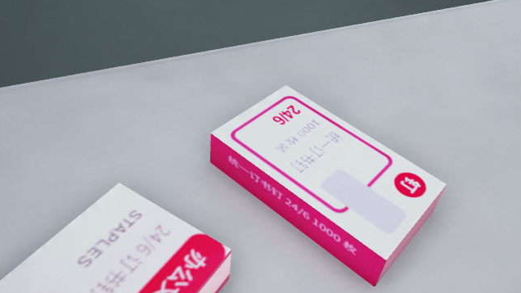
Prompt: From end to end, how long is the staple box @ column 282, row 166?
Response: about 2.7 inches

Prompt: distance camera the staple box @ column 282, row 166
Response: about 5.9 inches

